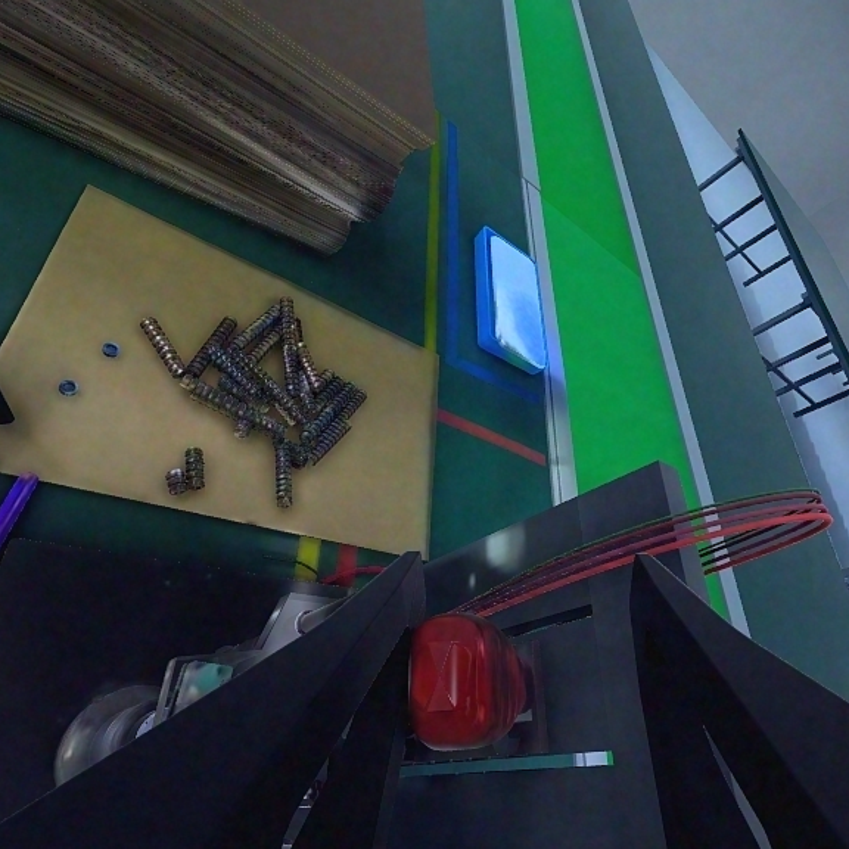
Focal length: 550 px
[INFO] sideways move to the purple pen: left by 0.292m
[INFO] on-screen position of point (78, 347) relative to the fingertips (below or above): above
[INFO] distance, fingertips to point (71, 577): 0.332m
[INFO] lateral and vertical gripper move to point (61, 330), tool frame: left by 0.321m and down by 0.036m
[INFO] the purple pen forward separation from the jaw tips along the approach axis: 0.160m
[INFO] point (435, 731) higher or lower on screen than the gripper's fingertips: lower
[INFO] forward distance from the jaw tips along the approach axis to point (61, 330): 0.271m
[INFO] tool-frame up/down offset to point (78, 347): down by 0.047m
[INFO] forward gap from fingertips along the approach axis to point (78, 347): 0.270m
